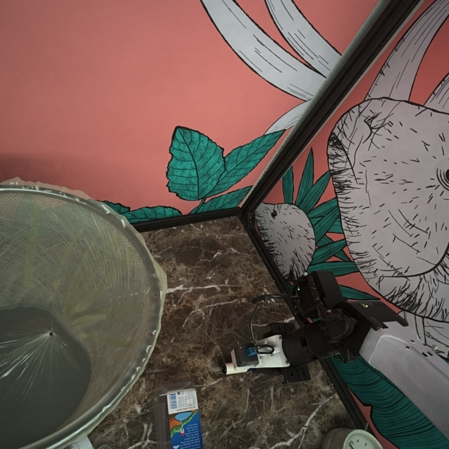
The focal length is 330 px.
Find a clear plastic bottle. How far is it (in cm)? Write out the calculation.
Position in the image: (178, 434)
Endpoints: (155, 418), (199, 414)
Apparent size = sqrt((199 - 155)**2 + (418 - 414)**2) = 44 px
Physical size ~ 7.2 cm
Depth = focal length * physical size / apparent size = 330 * 7.2 / 44 = 54.0 cm
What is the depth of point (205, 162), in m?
0.719
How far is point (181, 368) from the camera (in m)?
0.609
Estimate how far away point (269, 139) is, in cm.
75.5
